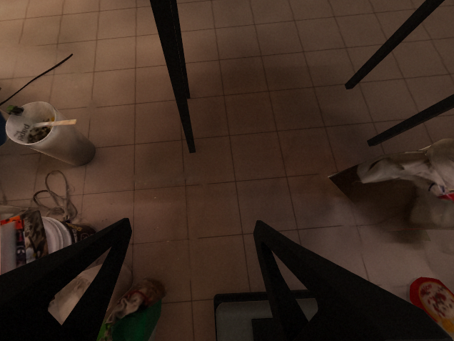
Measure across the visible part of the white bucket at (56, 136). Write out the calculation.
Real size ≈ 21.9 cm
Opposite edges: (42, 152), (58, 111)
Size in the image = √((58 - 42)² + (152 - 111)²) = 44 px
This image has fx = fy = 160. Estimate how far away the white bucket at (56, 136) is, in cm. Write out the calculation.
Depth = focal length · real size / size in the image = 160 · 21.9 / 44 = 79.6 cm
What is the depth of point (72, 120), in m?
0.68
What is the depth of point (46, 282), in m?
0.05
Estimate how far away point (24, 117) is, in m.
0.80
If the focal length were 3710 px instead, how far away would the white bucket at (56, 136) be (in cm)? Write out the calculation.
Depth = focal length · real size / size in the image = 3710 · 21.9 / 44 = 1846.6 cm
